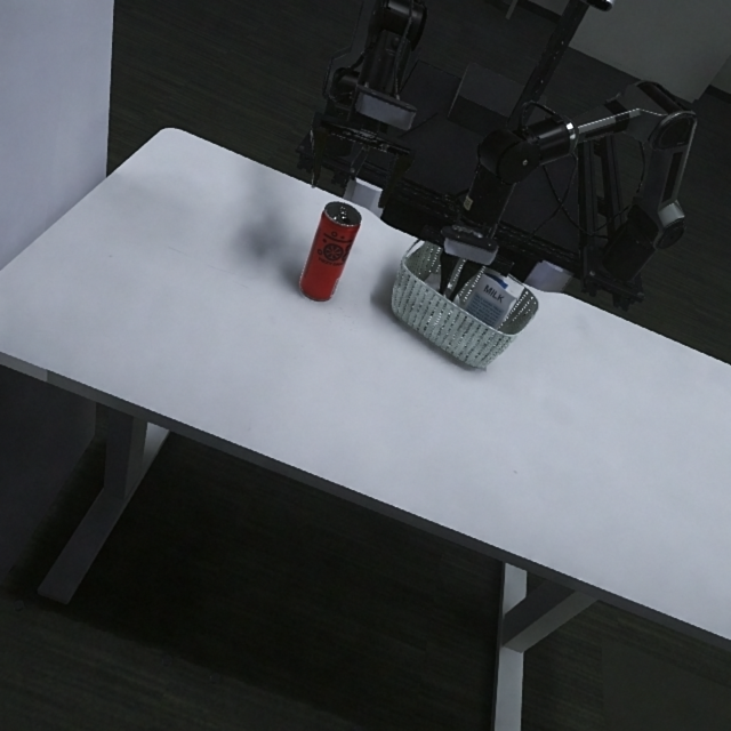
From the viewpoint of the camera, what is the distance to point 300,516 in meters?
1.571

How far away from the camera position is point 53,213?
2.924 ft

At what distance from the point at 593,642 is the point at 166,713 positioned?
3.371ft

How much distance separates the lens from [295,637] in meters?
1.374

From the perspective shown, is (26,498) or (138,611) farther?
(138,611)

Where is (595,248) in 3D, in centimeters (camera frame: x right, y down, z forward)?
(46.7, -23.8, 129.8)

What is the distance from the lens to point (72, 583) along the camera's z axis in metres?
1.277

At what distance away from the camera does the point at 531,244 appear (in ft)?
4.370

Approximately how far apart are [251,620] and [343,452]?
74.9 cm

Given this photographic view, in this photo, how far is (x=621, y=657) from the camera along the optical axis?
160.1 cm

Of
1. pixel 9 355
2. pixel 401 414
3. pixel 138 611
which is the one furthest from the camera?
pixel 138 611

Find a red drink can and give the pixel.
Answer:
(339, 232)

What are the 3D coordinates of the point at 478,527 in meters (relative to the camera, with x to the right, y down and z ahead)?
(0.139, 0.200, 0.790)

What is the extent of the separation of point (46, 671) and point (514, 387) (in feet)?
3.282

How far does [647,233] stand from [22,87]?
3.326ft

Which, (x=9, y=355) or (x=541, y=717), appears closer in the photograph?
(x=9, y=355)

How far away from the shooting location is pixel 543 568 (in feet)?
2.586

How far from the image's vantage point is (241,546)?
1471 mm
